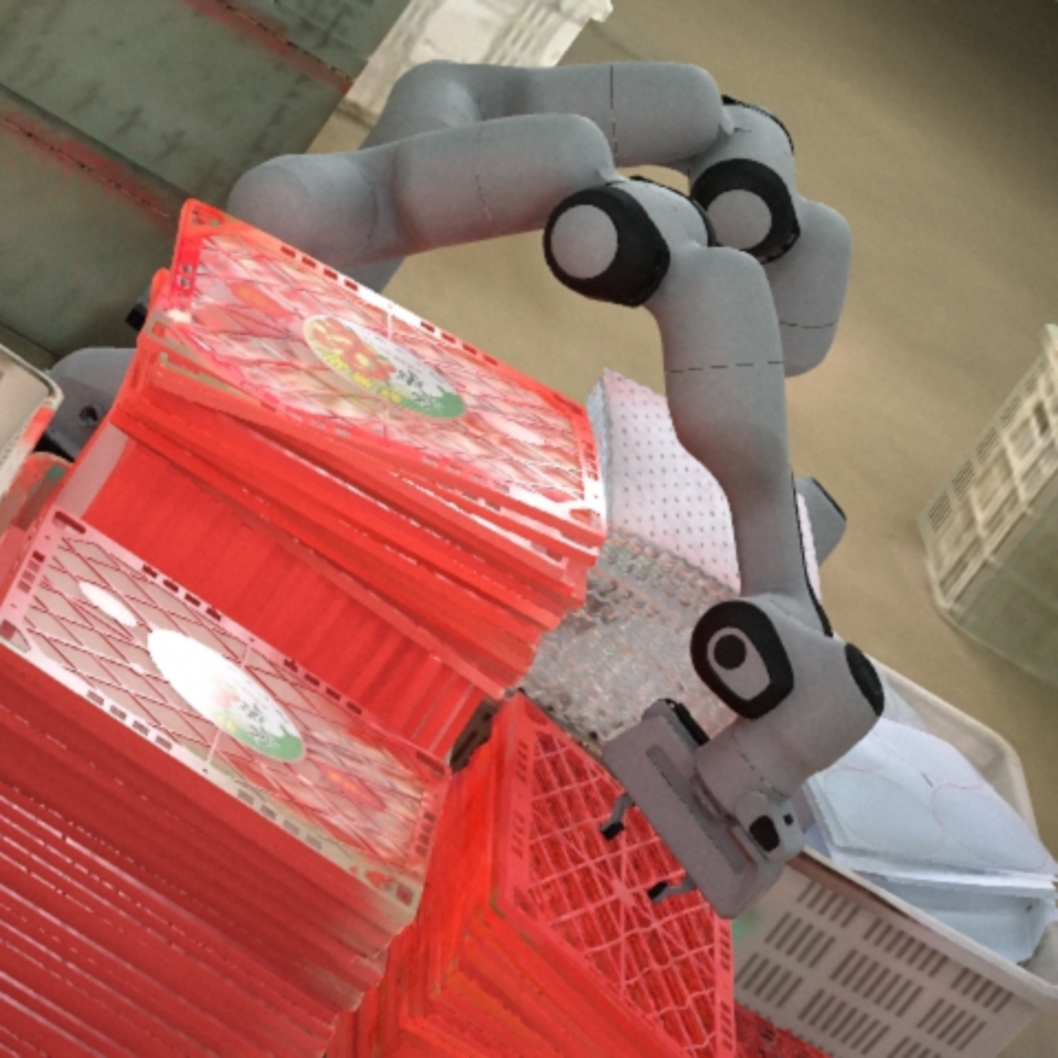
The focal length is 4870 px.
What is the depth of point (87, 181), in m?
5.283
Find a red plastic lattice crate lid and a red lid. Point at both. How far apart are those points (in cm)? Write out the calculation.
Red plastic lattice crate lid: pixel (541, 931), depth ~ 427.0 cm
Red lid: pixel (463, 422), depth ~ 424.0 cm
Gap in the image plane ~ 45.1 cm
Depth gap = 427.0 - 424.0 = 3.0 cm
Straight-line distance = sqrt(gap in the image plane**2 + depth gap**2) = sqrt(45.1**2 + 3.0**2) = 45.2 cm
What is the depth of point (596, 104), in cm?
500.1
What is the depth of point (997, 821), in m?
5.007
